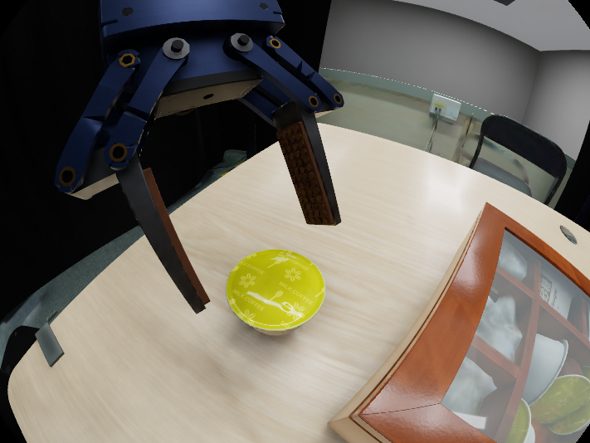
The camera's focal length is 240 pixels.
Prompt: i need the depth for the green topped coffee capsule seen at (267, 281)
Report lengths in centimeters.
Response: Measured from the camera, the green topped coffee capsule seen at (267, 281) is 12.5 cm away.

Prompt: Camera-wise, the point at (245, 357) or the folding chair seen at (548, 151), which is closer?
Response: Checking the point at (245, 357) against the folding chair seen at (548, 151), the one with less depth is the point at (245, 357).

Prompt: How long would a straight line from the folding chair seen at (548, 151) to the green topped coffee capsule seen at (267, 281) be in centimeters?
Response: Between the folding chair seen at (548, 151) and the green topped coffee capsule seen at (267, 281), the distance is 114.8 cm.

Prompt: Need depth of the point at (160, 325) from the camera. Report lengths in centimeters.
Response: From the viewpoint of this photo, the point at (160, 325) is 13.4 cm away.

Prompt: depth of the point at (319, 440)
Report lengths in centimeters.
Response: The distance between the camera and the point at (319, 440) comes out to 8.8 cm.

Prompt: Is the point at (302, 203) farther from the camera than the point at (207, 228)? Return a boolean.
Response: false

